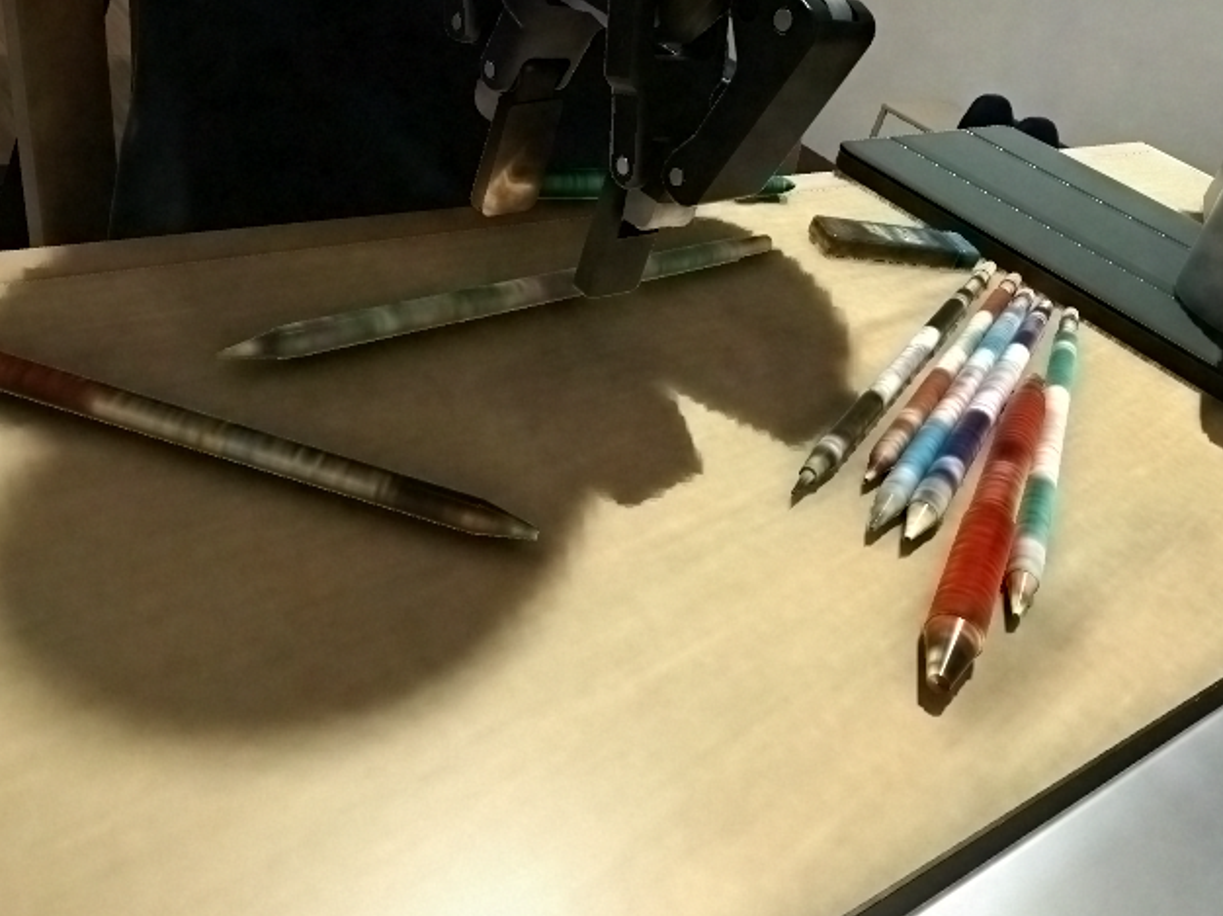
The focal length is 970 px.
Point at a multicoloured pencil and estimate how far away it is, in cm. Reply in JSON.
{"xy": [258, 346], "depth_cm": 22.9}
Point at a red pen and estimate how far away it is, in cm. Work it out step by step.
Location: (1003, 479)
Endpoints: (959, 525), (1013, 540)
Apparent size = √((1013 − 959)² + (540 − 525)²) = 56 px
Real size ≈ 1.4 cm
Distance from the camera = focal length × real size ÷ apparent size = 970 × 1.4 ÷ 56 = 24.2 cm
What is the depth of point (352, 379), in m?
0.24
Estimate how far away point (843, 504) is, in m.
0.25
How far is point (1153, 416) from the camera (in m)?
0.35
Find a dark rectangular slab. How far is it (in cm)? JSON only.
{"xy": [1141, 247], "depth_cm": 47.4}
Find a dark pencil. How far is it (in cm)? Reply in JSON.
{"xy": [129, 411], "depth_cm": 19.9}
